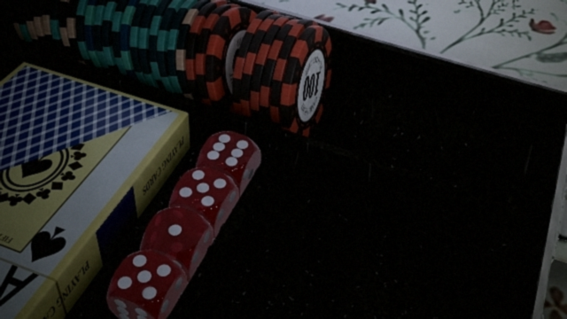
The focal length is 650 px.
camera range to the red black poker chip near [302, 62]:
20.4 cm
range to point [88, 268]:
17.8 cm
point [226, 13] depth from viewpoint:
21.3 cm
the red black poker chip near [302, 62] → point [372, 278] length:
7.0 cm
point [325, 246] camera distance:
19.5 cm
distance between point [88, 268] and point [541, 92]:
15.2 cm
